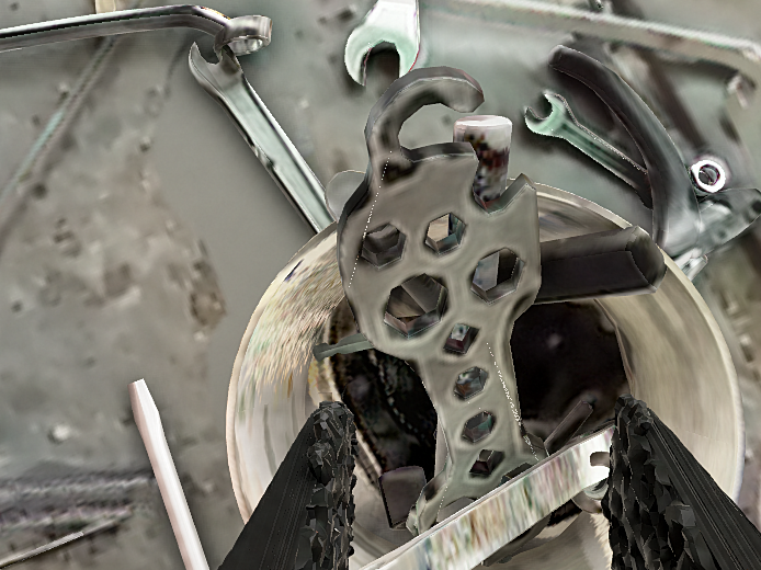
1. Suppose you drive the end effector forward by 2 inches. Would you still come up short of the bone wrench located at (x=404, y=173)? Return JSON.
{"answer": true}
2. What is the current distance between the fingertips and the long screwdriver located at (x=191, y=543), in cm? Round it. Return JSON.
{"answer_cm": 25}
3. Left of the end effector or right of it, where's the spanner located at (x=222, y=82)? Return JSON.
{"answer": "left"}
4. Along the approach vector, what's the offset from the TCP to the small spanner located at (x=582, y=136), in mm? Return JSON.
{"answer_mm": 224}
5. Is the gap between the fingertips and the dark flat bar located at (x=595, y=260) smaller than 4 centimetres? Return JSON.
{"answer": false}
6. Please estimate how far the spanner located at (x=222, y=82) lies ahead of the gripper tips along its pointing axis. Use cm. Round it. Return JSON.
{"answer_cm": 24}
